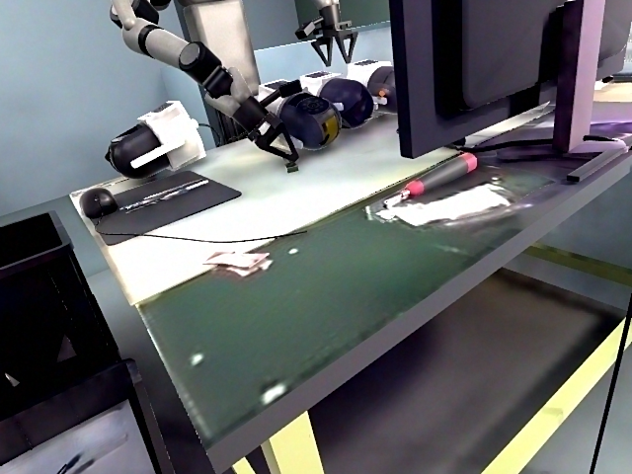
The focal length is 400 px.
distance camera to the computer monitor near (452, 80) ... 48.0 cm
camera depth of the black computer mouse near (94, 197) ... 72.8 cm
depth reading for point (186, 344) ... 36.1 cm
the computer monitor near (452, 80) to the black computer mouse near (94, 197) straight line ... 62.4 cm
which farther point (39, 335) vs point (162, 209) ... Point (39, 335)
depth at point (509, 197) ... 50.4 cm
nearer item, point (214, 261) vs point (471, 322) ... Point (214, 261)
